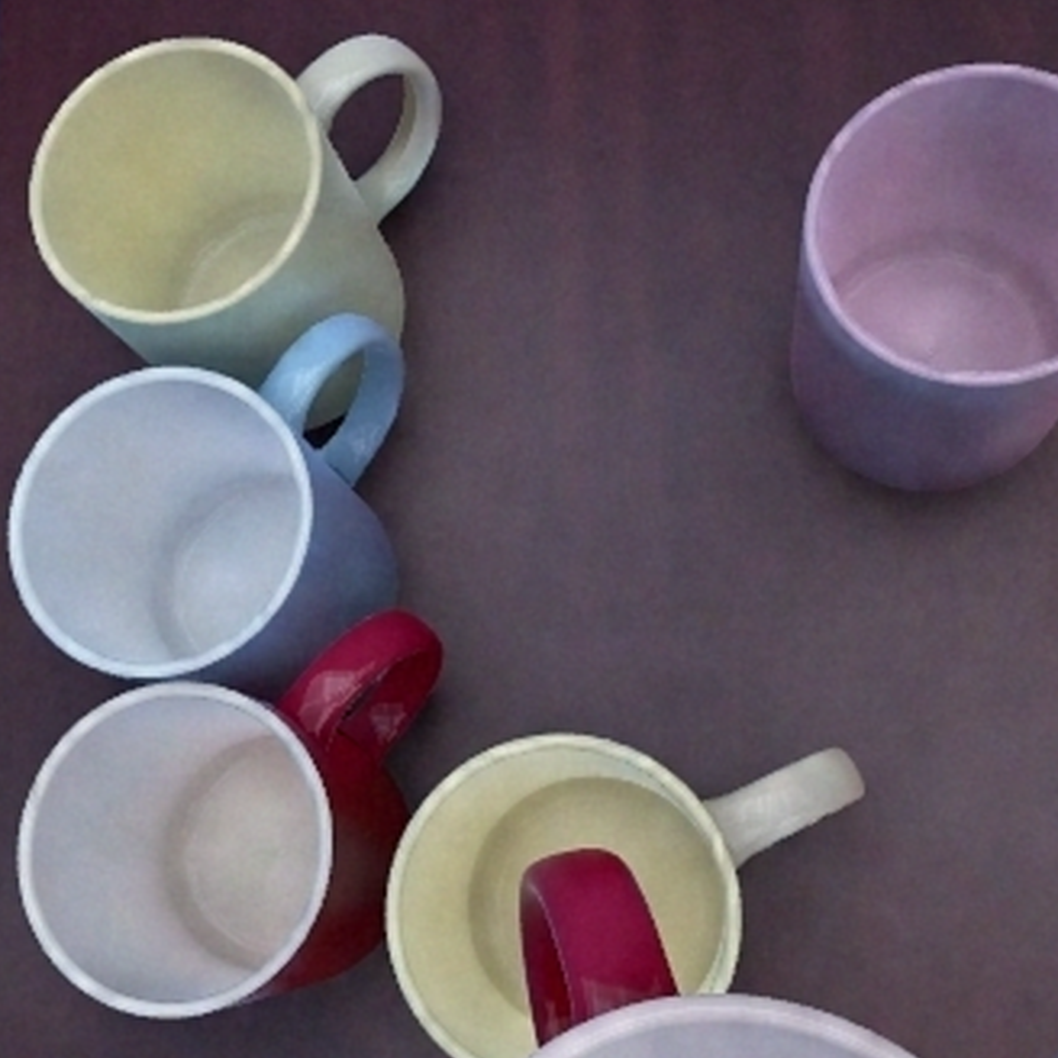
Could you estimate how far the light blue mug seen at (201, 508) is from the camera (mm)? roughly 446 mm
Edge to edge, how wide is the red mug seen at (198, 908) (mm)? roughly 110 mm
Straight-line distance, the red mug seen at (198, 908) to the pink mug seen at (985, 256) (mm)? roughly 307 mm
